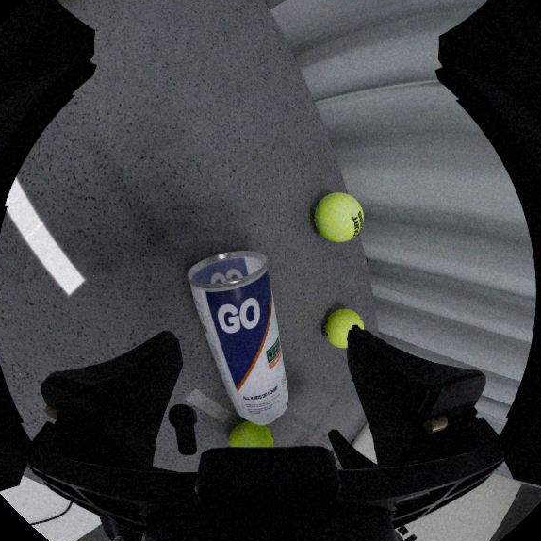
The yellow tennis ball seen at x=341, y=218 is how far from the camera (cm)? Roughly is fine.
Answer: about 29 centimeters
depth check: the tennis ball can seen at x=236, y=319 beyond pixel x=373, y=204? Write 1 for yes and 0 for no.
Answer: 0
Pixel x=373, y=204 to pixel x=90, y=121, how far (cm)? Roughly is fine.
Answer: about 39 centimeters
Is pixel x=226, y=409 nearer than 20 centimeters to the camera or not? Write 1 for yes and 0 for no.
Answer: 0
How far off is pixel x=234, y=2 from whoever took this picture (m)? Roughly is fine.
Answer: about 0.17 meters
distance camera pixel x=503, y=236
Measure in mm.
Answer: about 238 millimeters
